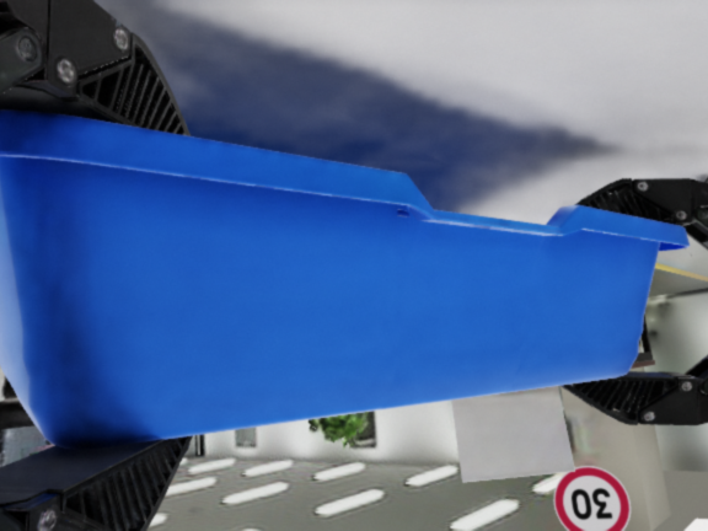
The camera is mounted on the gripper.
The blue bin at (x=269, y=310) lies at a distance from the spot at pixel (x=654, y=164) of about 0.279m.
From the look of it, the blue bin at (x=269, y=310) is 0.168m from the camera.
From the viewpoint of this photo, the spot at pixel (x=355, y=409) is 0.195m away.
